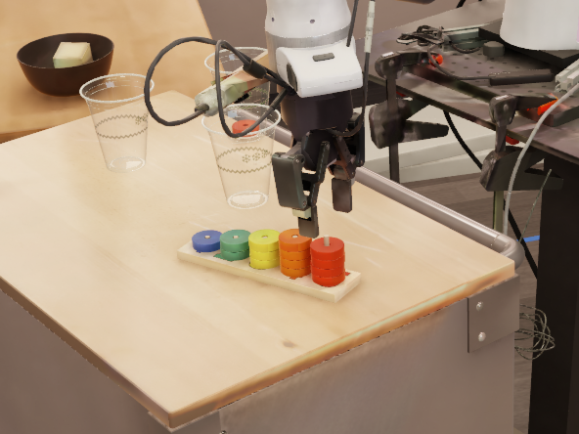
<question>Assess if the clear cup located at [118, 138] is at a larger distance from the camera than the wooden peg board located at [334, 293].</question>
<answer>Yes</answer>
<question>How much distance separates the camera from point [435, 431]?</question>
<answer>Seen from the camera, point [435, 431] lies at a depth of 1.67 meters.</answer>
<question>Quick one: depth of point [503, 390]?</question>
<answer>The distance between the lens and point [503, 390] is 1.72 meters.</answer>
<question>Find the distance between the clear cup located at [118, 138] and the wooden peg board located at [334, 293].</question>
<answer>Measured point to point, the clear cup located at [118, 138] and the wooden peg board located at [334, 293] are 0.44 meters apart.</answer>
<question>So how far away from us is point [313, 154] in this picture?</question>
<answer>The z-distance from the camera to point [313, 154] is 1.53 meters.</answer>
